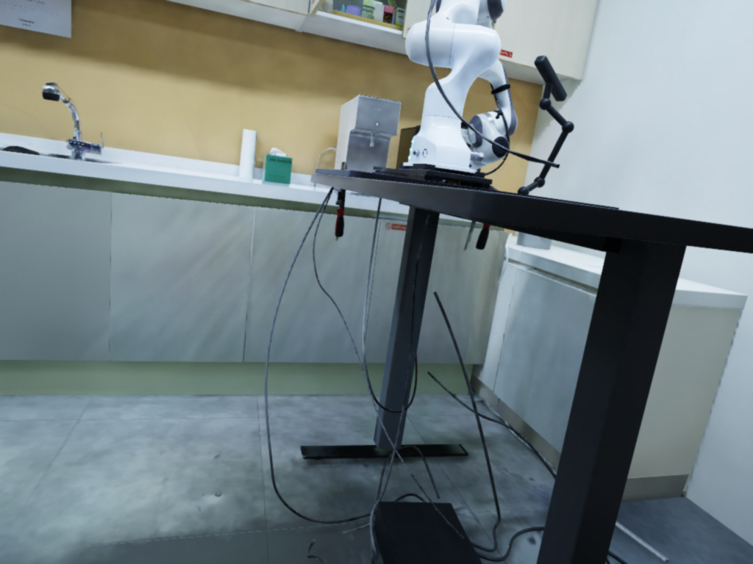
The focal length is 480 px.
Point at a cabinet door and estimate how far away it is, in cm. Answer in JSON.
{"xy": [159, 297], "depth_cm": 170.5}
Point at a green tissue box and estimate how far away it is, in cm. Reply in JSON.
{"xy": [278, 173], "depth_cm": 216.3}
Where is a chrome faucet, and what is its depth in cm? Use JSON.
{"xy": [51, 88], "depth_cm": 166.3}
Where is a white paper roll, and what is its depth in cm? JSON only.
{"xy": [250, 142], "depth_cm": 215.6}
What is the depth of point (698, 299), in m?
1.439
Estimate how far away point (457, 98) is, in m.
1.283
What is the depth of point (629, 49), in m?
2.017
